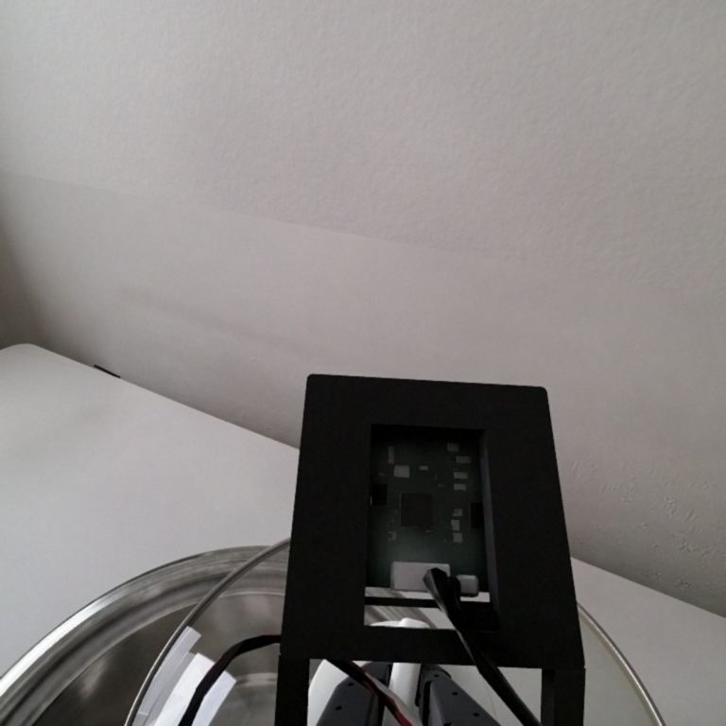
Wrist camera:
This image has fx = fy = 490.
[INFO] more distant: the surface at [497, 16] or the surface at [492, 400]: the surface at [497, 16]
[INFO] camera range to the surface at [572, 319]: 40.4 centimeters
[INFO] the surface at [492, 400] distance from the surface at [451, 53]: 35.1 centimeters
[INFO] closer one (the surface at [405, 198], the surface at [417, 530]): the surface at [417, 530]
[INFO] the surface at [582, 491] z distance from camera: 48.0 centimeters
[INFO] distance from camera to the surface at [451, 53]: 35.4 centimeters
